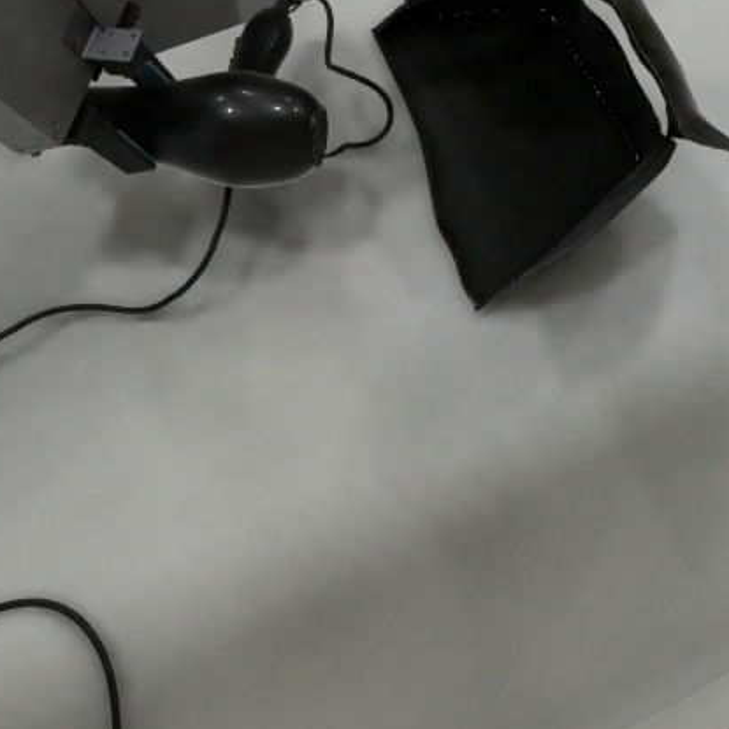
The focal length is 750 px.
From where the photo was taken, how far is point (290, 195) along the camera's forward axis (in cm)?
62.0

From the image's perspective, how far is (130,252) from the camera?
59.9cm

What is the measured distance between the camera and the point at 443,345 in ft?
1.91

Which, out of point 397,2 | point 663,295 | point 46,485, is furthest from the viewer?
point 397,2

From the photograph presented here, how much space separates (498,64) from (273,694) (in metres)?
0.54

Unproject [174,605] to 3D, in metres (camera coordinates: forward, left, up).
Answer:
(0.518, 0.126, -0.155)

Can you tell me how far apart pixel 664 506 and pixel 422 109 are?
369 mm

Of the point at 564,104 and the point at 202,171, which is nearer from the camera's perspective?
the point at 202,171

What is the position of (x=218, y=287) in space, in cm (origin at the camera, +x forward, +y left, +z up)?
(59.1, 11.7, 6.3)

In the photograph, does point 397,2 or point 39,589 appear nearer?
point 39,589

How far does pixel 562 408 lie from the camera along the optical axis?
56.9cm

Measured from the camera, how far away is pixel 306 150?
19.74 inches

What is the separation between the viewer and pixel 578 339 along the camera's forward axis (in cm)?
58.6

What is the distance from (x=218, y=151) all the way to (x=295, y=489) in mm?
241

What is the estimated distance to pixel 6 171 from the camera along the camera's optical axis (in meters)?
0.62

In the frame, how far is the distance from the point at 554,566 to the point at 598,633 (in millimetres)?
45

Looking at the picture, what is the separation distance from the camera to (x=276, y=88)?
49.3 centimetres
